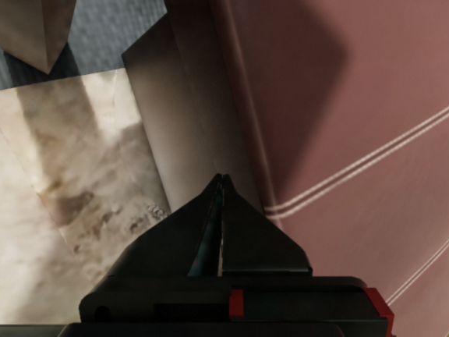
(1) what in-plane offset gets the end effector aligned with the point at column 125, row 87 in the wrist cam view
Solution: 161 millimeters left / 53 millimeters up
(2) Distance, please: fingertips to the point at column 8, row 274.
Solution: 414 millimeters
(3) Give me the depth of the point at column 125, row 87.
Solution: 435 millimeters
